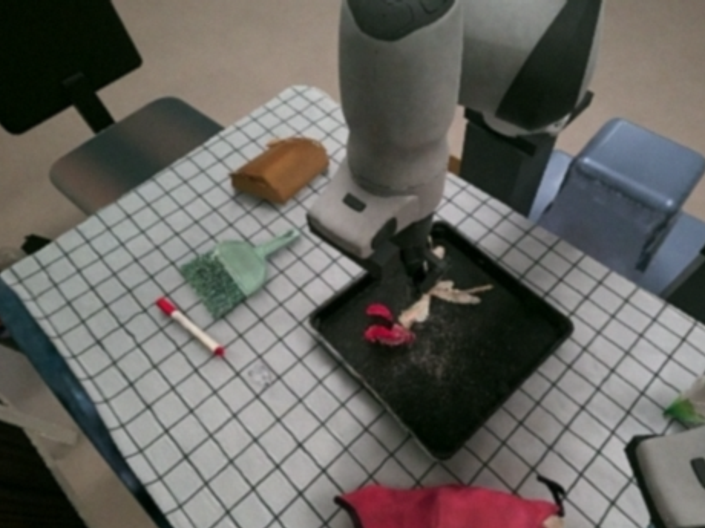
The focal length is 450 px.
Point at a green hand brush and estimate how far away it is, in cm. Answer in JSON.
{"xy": [252, 264], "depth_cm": 72.1}
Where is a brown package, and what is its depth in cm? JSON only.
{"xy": [275, 176], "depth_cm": 76.6}
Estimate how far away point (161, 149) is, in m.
1.209
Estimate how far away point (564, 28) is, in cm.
31.0
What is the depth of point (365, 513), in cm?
54.5
